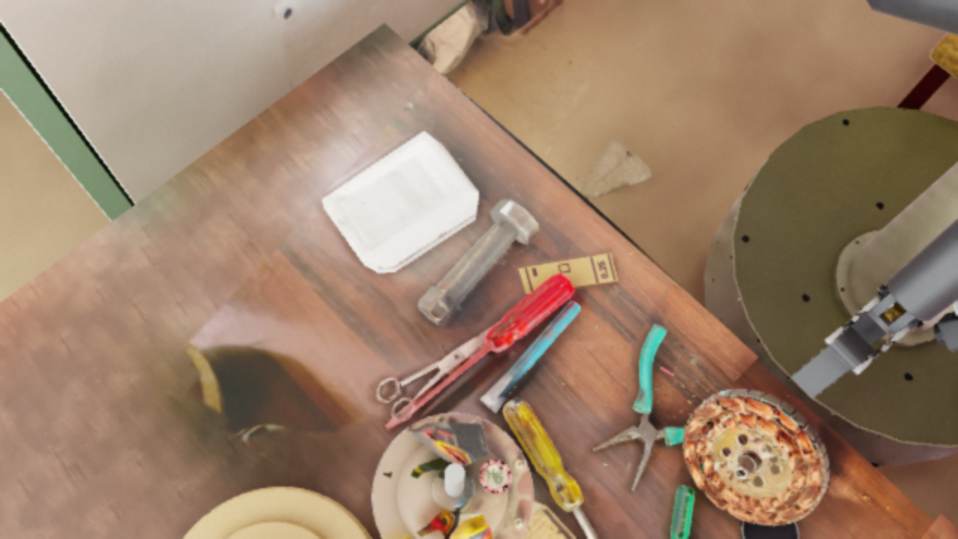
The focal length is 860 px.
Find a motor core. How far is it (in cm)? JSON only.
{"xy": [738, 445], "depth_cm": 78.2}
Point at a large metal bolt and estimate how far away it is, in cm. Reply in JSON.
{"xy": [436, 301], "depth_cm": 85.3}
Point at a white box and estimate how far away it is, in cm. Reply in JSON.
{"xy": [406, 213], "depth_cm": 90.6}
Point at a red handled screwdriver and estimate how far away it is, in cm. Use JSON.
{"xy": [542, 300], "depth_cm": 86.4}
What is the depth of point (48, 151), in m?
1.79
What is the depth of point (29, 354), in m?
0.85
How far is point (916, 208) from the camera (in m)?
1.15
